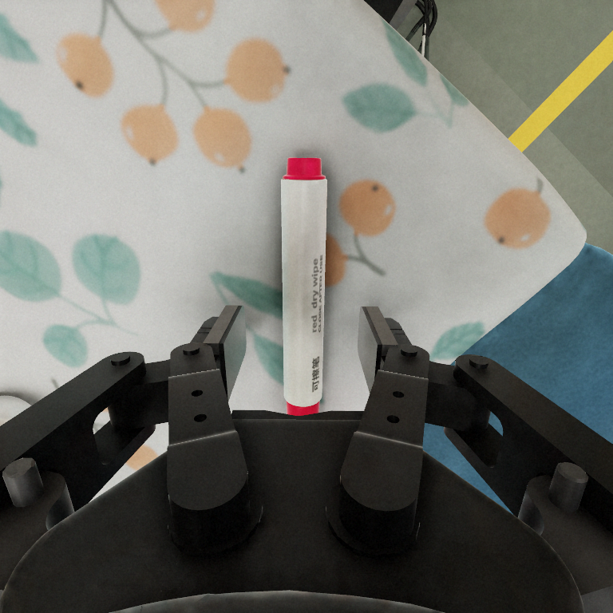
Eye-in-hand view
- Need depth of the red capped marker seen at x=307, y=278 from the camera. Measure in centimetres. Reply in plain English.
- In this image, the depth of the red capped marker seen at x=307, y=278 is roughly 14.4 centimetres.
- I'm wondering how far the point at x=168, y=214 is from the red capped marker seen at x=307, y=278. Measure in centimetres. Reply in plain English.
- In the real scene, the red capped marker seen at x=307, y=278 and the point at x=168, y=214 are separated by 6.3 centimetres, point to point.
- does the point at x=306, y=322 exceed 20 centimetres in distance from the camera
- No
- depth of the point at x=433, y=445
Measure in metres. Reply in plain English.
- Relative to the camera, the point at x=433, y=445 sits at a depth of 0.197 metres.
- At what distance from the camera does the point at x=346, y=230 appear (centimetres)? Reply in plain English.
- Measured from the camera, the point at x=346, y=230 is 15.5 centimetres away.
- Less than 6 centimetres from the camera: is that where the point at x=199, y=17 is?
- No
